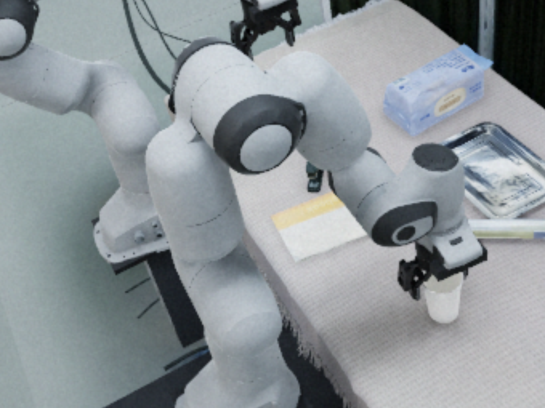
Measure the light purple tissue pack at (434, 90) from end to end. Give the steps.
Actual size ~ 26.0 cm
Opposite edges: (389, 117), (490, 59)
Size in pixels = sqrt((490 - 389)**2 + (117 - 59)**2) = 116 px
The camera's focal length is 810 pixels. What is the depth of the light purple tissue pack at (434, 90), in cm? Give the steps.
Depth = focal length * actual size / size in pixels = 810 * 26.0 / 116 = 181.6 cm
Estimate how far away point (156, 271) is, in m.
1.79
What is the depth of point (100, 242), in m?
1.78
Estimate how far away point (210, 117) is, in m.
0.96
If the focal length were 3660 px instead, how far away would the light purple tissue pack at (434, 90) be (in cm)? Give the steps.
Depth = focal length * actual size / size in pixels = 3660 * 26.0 / 116 = 820.3 cm
